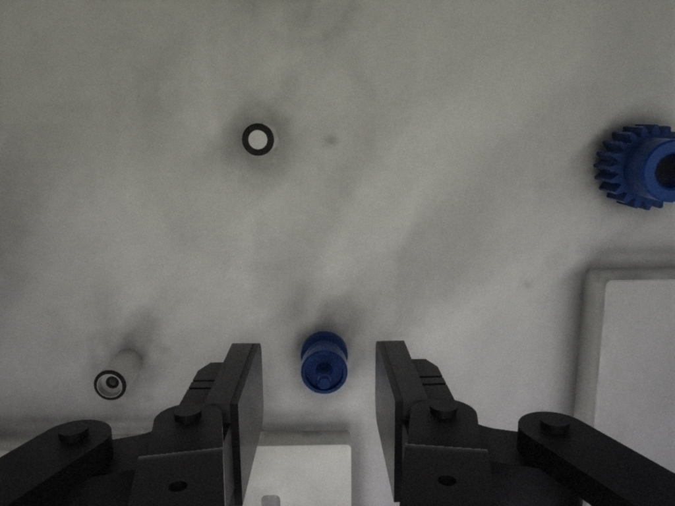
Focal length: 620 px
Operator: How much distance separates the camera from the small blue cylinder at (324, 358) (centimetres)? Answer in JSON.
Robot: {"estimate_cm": 16.6}
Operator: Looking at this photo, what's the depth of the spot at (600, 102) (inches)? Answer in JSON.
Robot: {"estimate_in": 6.5}
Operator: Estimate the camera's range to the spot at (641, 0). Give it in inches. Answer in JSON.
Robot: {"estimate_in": 6.3}
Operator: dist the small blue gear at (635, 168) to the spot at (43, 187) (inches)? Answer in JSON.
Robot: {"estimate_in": 6.0}
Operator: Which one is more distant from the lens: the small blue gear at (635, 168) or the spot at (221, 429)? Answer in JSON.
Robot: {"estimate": "small blue gear at (635, 168)"}
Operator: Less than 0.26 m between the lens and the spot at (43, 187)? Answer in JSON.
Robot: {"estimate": true}
